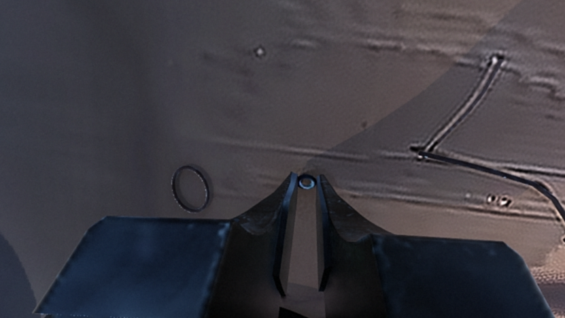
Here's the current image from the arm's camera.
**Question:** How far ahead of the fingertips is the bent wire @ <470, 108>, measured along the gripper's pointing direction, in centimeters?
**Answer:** 3.6 cm more.

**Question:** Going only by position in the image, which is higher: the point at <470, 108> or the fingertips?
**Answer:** In the image, the point at <470, 108> appears higher than the fingertips.

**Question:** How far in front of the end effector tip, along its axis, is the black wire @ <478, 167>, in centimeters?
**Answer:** Approximately 1.1 cm.

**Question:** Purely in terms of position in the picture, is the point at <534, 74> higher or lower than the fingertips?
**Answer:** In the picture, the point at <534, 74> appears higher than the fingertips.

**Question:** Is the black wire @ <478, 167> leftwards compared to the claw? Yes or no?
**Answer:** No.

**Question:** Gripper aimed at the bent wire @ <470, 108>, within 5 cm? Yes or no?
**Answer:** No.

